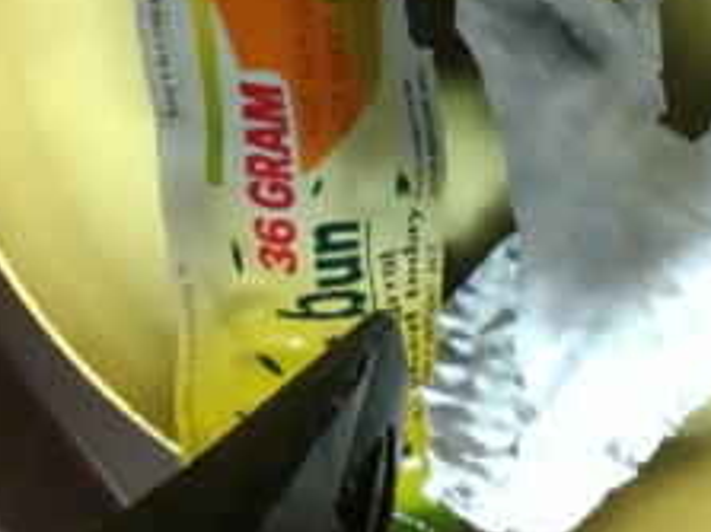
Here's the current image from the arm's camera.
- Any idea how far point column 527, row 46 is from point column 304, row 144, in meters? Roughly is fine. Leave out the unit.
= 0.05
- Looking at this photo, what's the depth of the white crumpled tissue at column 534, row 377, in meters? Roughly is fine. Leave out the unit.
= 0.11
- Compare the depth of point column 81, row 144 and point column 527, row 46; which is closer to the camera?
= point column 527, row 46
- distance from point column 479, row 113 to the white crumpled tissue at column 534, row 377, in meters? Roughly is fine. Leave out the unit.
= 0.05
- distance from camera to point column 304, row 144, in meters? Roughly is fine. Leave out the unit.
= 0.13
